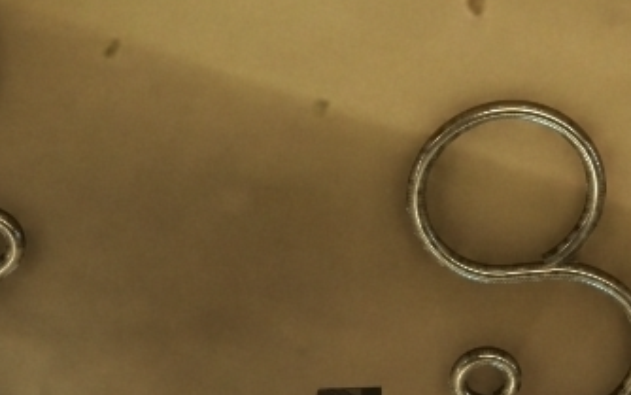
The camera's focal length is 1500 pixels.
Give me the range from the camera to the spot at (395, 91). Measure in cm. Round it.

From where the picture was taken, the spot at (395, 91) is about 26 centimeters away.

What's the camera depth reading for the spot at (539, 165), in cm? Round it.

In this image, the depth of the spot at (539, 165) is roughly 27 centimeters.

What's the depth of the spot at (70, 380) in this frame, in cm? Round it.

In camera coordinates, the spot at (70, 380) has a depth of 29 centimeters.

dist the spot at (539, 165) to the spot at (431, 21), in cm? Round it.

The spot at (539, 165) and the spot at (431, 21) sit about 3 centimeters from each other.

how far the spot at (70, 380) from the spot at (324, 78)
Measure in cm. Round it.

From the spot at (70, 380) to the spot at (324, 78) it is 8 centimeters.

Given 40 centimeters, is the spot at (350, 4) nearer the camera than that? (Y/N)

Y

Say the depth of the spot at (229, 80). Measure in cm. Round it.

The estimated depth of the spot at (229, 80) from the camera is 26 centimeters.

